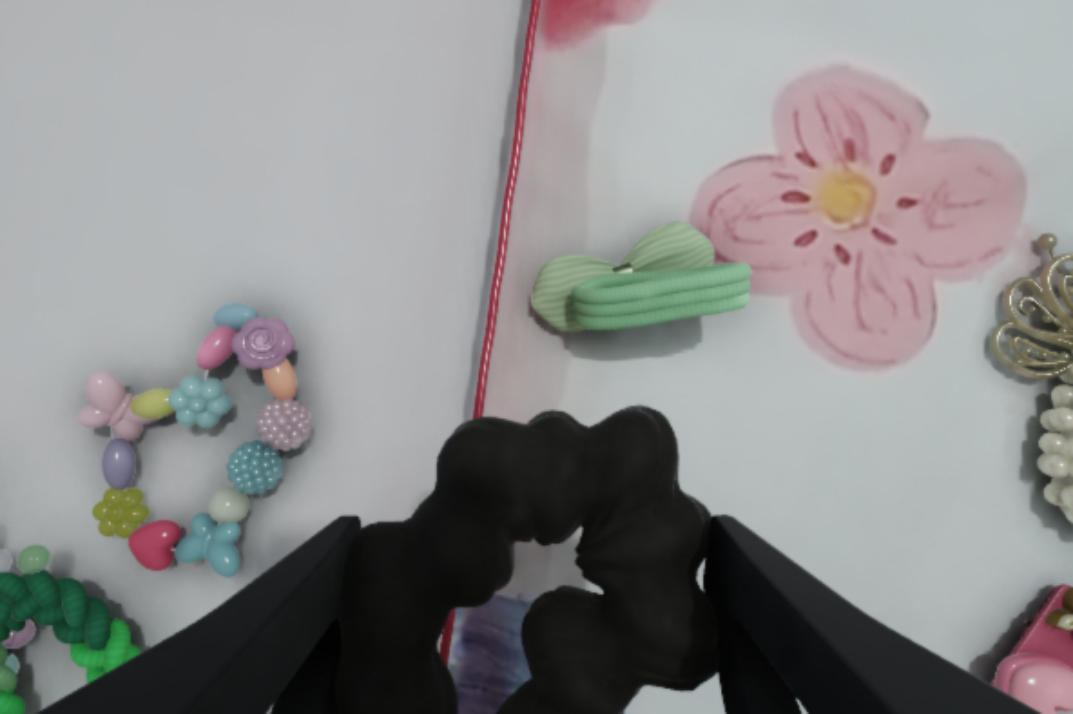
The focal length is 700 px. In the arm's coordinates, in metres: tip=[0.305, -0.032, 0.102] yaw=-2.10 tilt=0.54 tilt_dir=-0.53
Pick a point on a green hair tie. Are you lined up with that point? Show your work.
Green hair tie: at (560, 296)
Going straight down, the gripper lands at: (534, 488)
Offset right in the image: about 0.007 m
Offset up in the image: about 0.049 m
Image right, in the arm's axes = (cos(yaw), sin(yaw)) = (cos(-2.10), sin(-2.10)) = (-0.505, -0.863)
Image up, in the arm's axes = (-sin(yaw), cos(yaw)) = (0.863, -0.505)
Move = offset right * image right + offset up * image up = 0.007 * (-0.505, -0.863) + 0.049 * (0.863, -0.505) = (0.039, -0.031) m
Target = tip + move = (0.305, -0.032) + (0.039, -0.031) = (0.344, -0.063) m
Distance to move = sqrt(0.039^2 + (-0.031)^2) = 0.050 m
Lined up (within 0.02 m)? 0.050 >= 0.02, so no
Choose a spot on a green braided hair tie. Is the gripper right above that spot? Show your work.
Green braided hair tie: at (13, 604)
Going straight down, the gripper lands at: (534, 488)
Offset right in the image: about -0.122 m
Offset up in the image: about -0.025 m
Image right, in the arm's axes = (cos(yaw), sin(yaw)) = (cos(-2.10), sin(-2.10)) = (-0.505, -0.863)
Image up, in the arm's axes = (-sin(yaw), cos(yaw)) = (0.863, -0.505)
Move = offset right * image right + offset up * image up = -0.122 * (-0.505, -0.863) + (-0.025) * (0.863, -0.505) = (0.040, 0.118) m
Target = tip + move = (0.305, -0.032) + (0.040, 0.118) = (0.345, 0.086) m
Distance to move = sqrt(0.040^2 + 0.118^2) = 0.125 m
Lined up (within 0.02 m)? 0.125 >= 0.02, so no
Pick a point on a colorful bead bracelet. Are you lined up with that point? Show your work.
Colorful bead bracelet: at (260, 343)
Going straight down, the gripper lands at: (534, 488)
Offset right in the image: about -0.068 m
Offset up in the image: about 0.037 m
Image right, in the arm's axes = (cos(yaw), sin(yaw)) = (cos(-2.10), sin(-2.10)) = (-0.505, -0.863)
Image up, in the arm's axes = (-sin(yaw), cos(yaw)) = (0.863, -0.505)
Move = offset right * image right + offset up * image up = -0.068 * (-0.505, -0.863) + 0.037 * (0.863, -0.505) = (0.066, 0.040) m
Target = tip + move = (0.305, -0.032) + (0.066, 0.040) = (0.371, 0.008) m
Distance to move = sqrt(0.066^2 + 0.040^2) = 0.077 m
Lined up (within 0.02 m)? 0.077 >= 0.02, so no
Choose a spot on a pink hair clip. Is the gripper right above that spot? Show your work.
Pink hair clip: at (1057, 618)
Going straight down, the gripper lands at: (534, 488)
Offset right in the image: about 0.129 m
Offset up in the image: about -0.031 m
Image right, in the arm's axes = (cos(yaw), sin(yaw)) = (cos(-2.10), sin(-2.10)) = (-0.505, -0.863)
Image up, in the arm's axes = (-sin(yaw), cos(yaw)) = (0.863, -0.505)
Move = offset right * image right + offset up * image up = 0.129 * (-0.505, -0.863) + (-0.031) * (0.863, -0.505) = (-0.092, -0.096) m
Target = tip + move = (0.305, -0.032) + (-0.092, -0.096) = (0.213, -0.128) m
Distance to move = sqrt((-0.092)^2 + (-0.096)^2) = 0.133 m
Lined up (within 0.02 m)? 0.133 >= 0.02, so no
